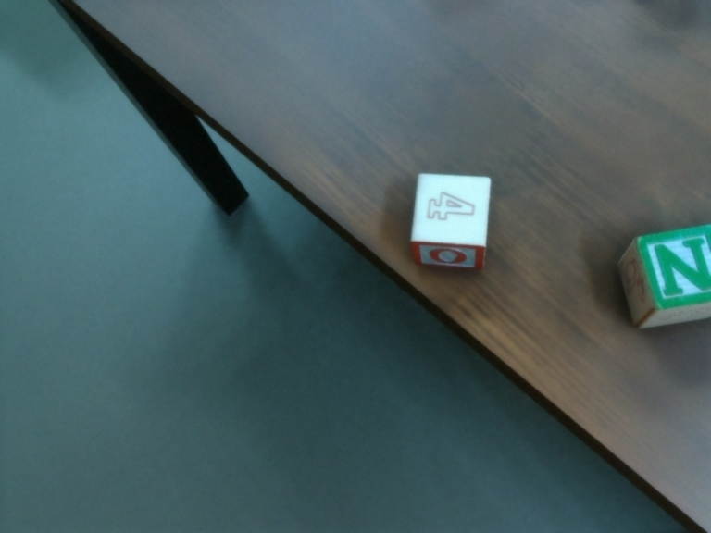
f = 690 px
closer to viewer point (427, 316) vs the white block seen at (445, 203):
The white block seen at (445, 203)
more remote of point (47, 281) and point (667, 169):
Point (47, 281)
point (645, 400) camera distance:
0.274 metres
point (557, 234) depth value:
0.301 metres
